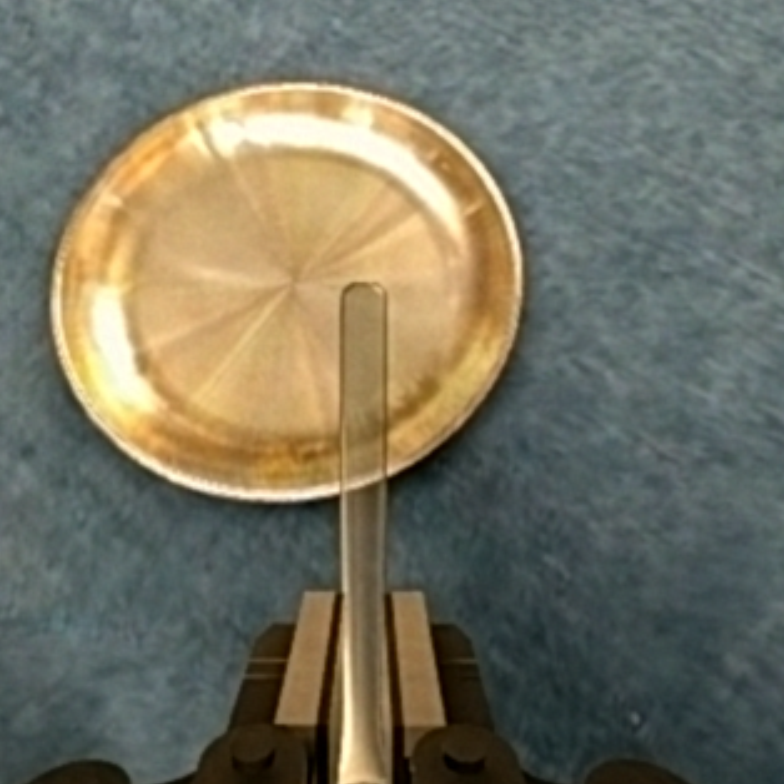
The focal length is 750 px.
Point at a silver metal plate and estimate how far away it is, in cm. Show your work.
Pixel: (161, 325)
Edge pixels: (49, 292), (521, 292)
Size in the image = 521 − 49 = 472 px
Actual size ≈ 13.9 cm
Distance from the camera = focal length × actual size ÷ size in the image = 750 × 13.9 ÷ 472 = 22.1 cm
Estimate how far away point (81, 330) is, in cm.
21.9
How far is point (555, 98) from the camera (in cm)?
27.1
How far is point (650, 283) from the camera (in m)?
0.237
